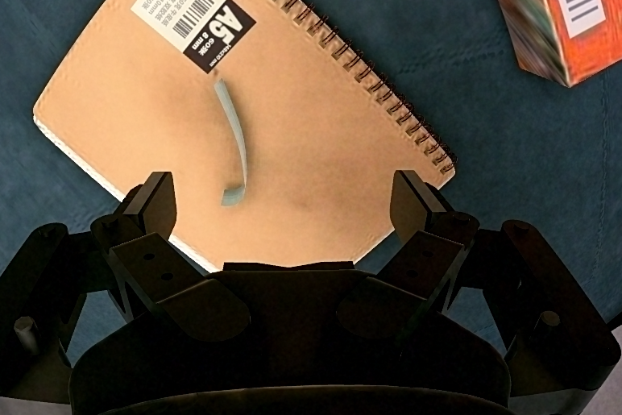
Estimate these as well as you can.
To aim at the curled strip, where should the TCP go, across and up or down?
left 0.029m; up 0.028m
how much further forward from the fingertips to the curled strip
0.049m
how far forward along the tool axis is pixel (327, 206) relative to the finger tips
0.059m
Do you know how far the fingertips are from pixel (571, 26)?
0.162m
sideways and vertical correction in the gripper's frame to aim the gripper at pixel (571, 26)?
right 0.141m; up 0.076m
